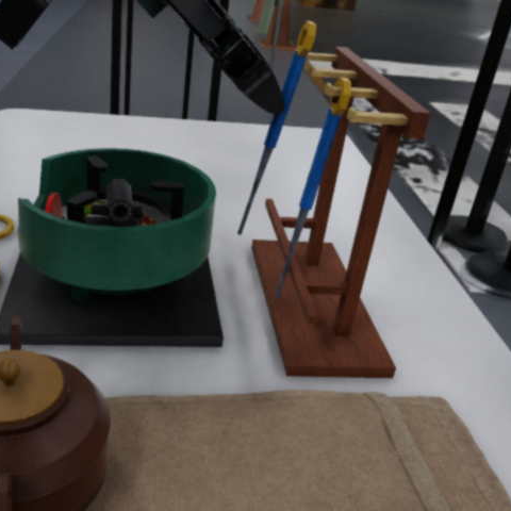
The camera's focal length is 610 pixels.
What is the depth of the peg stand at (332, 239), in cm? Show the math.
Real span ~ 26.5 cm
Opposite edges: (314, 376), (358, 56)
Apparent span = sqrt((358 - 314)**2 + (376 - 56)**2) = 323 px
Distance = focal length * real span / apparent span = 610 * 26.5 / 323 = 50.0 cm
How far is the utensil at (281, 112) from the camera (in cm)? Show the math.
Real span ~ 19.7 cm
Opposite edges: (241, 234), (311, 22)
Apparent span = sqrt((311 - 241)**2 + (234 - 22)**2) = 223 px
Distance = focal length * real span / apparent span = 610 * 19.7 / 223 = 53.9 cm
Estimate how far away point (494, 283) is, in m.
2.215
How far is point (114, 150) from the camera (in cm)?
61.1
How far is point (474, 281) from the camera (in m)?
2.234
